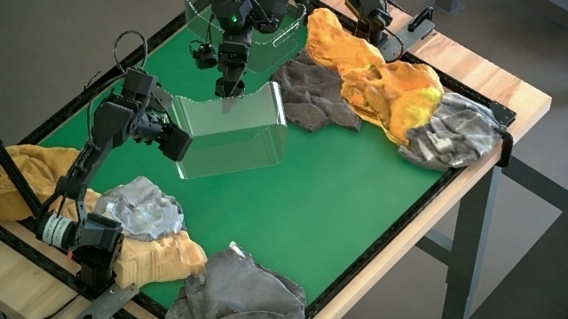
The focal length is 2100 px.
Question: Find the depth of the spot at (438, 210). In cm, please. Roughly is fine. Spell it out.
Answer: four hundred forty-two centimetres

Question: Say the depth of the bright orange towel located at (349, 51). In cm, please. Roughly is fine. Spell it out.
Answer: four hundred sixty-one centimetres

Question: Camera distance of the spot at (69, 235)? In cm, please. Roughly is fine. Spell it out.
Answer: three hundred eighty-six centimetres

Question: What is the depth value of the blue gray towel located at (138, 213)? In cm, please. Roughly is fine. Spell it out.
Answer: four hundred twenty-six centimetres

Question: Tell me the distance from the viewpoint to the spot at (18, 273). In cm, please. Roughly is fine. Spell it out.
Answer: four hundred twenty-four centimetres

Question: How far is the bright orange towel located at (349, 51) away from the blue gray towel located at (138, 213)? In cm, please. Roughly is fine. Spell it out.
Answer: sixty-six centimetres

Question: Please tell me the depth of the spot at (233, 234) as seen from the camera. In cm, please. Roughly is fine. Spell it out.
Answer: four hundred thirty-four centimetres

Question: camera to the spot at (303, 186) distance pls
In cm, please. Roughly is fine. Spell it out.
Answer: four hundred forty-four centimetres

